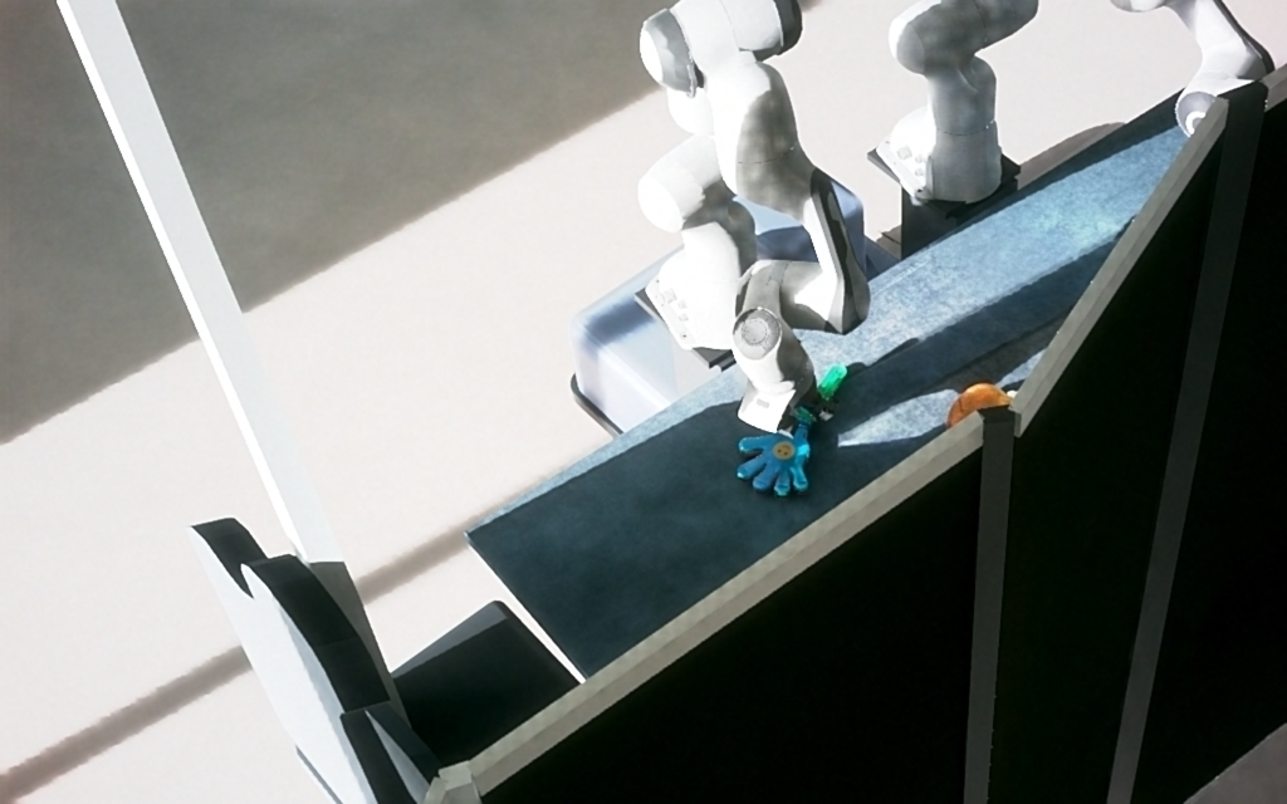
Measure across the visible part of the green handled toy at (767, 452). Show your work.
Actual span ≈ 10.6 cm
Edges: (740, 450), (809, 456)
Apparent span = √((809 - 740)² + (456 - 450)²) = 69 px
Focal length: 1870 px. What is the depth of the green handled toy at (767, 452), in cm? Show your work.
Depth = focal length × actual span / apparent span = 1870 × 10.6 / 69 = 287.3 cm
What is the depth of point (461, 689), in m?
2.934
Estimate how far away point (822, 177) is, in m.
2.509
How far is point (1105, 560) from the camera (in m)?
2.051
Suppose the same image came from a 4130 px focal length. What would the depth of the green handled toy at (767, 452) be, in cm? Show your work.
Depth = focal length × actual span / apparent span = 4130 × 10.6 / 69 = 634.5 cm
